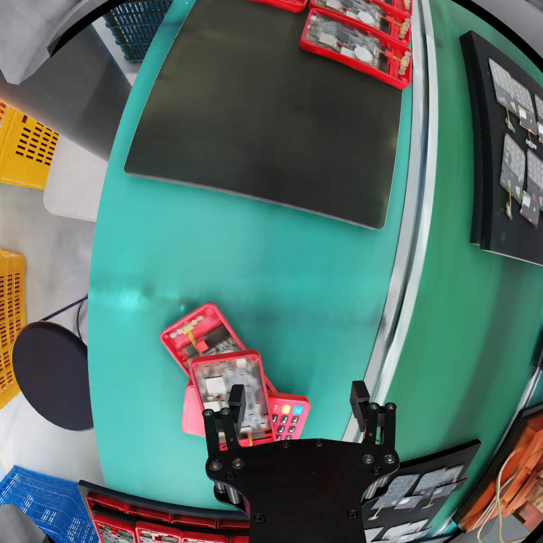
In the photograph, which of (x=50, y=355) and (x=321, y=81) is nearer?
(x=321, y=81)

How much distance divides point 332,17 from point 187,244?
0.948ft

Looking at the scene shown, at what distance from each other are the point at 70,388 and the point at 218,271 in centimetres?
60.8

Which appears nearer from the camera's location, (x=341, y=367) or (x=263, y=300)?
(x=263, y=300)

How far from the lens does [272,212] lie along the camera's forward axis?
251 mm

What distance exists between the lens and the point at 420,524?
357 mm

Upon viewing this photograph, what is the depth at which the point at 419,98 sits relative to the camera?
253mm

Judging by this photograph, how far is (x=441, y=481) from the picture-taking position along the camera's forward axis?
0.337m

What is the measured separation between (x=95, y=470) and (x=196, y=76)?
174.8 cm

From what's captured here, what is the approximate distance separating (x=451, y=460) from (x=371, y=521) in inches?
7.04

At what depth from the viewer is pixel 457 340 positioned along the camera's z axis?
312 mm

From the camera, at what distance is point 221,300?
10.01 inches

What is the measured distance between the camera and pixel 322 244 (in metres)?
0.261

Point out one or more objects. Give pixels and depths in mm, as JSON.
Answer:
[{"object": "stool", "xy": [60, 379], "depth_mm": 518}, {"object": "circuit board", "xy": [399, 489], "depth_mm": 318}]

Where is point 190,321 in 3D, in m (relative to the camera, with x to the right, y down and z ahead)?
(-0.076, 0.046, 0.250)

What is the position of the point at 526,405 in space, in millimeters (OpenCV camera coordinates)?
(554, 291, 369)

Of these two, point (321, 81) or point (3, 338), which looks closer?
point (321, 81)

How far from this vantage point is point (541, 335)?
34.1 cm
